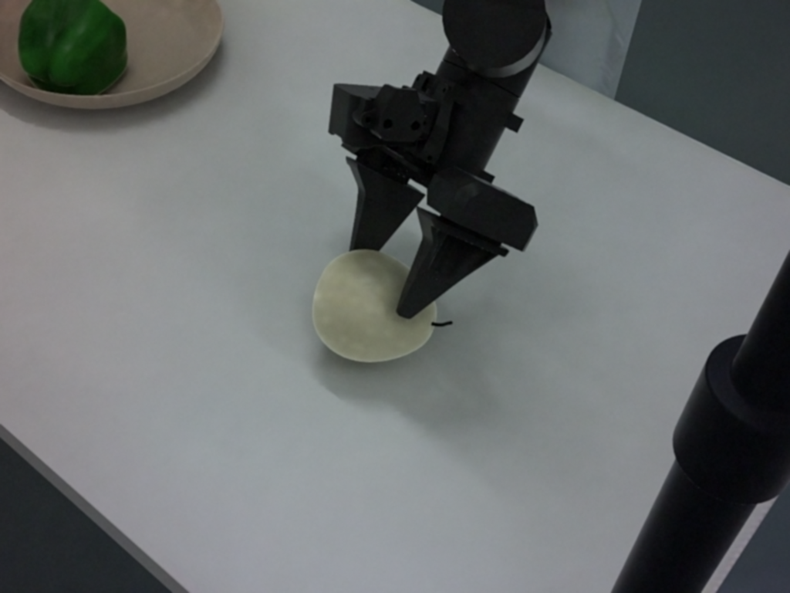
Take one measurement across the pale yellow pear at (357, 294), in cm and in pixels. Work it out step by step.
True span ~ 7.9 cm
Edges: (331, 261), (405, 354)
Span in the image = sqrt((405 - 331)**2 + (354 - 261)**2) = 119 px
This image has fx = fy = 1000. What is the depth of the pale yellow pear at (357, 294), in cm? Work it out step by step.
Depth = focal length * true span / span in the image = 1000 * 7.9 / 119 = 66.4 cm
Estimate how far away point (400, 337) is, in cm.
65.2
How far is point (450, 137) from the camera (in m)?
0.631
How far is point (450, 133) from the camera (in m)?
0.630
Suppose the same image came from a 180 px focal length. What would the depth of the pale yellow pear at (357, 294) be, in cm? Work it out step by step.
Depth = focal length * true span / span in the image = 180 * 7.9 / 119 = 11.9 cm
